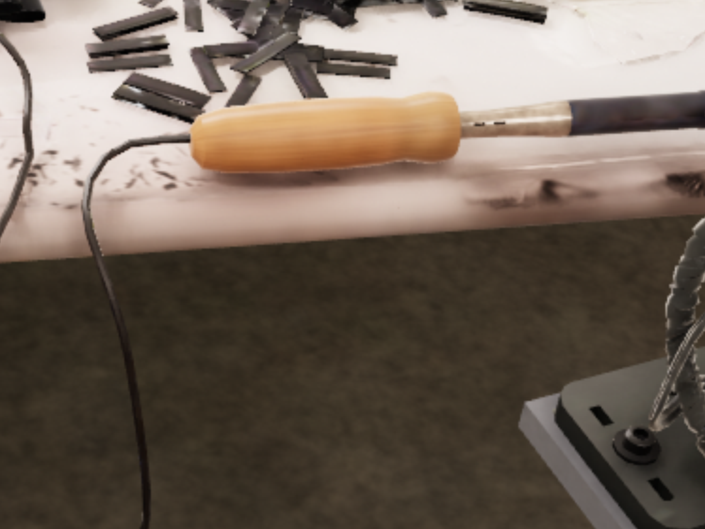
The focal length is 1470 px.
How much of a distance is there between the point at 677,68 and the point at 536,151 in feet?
0.357

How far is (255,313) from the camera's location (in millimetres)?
1606

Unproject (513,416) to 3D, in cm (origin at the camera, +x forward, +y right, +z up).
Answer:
(152.5, 16.5, -15.7)

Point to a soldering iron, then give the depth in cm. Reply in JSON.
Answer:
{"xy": [270, 127], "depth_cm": 60.4}

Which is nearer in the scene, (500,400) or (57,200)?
(57,200)

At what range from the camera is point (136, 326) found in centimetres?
156.9

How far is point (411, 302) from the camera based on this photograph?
1.649 meters

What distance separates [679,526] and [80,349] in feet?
3.711

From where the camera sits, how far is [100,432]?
1443 mm

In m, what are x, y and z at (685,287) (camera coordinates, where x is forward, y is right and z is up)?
(0.447, 0.098, -0.007)

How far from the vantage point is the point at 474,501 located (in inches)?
56.21

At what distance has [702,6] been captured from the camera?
0.771 m

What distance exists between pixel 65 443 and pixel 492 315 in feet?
1.652

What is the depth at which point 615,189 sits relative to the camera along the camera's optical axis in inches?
25.51

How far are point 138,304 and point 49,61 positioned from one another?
3.076 feet

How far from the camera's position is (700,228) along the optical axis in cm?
43.7

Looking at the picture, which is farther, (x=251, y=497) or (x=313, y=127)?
(x=251, y=497)

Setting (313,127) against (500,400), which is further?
(500,400)
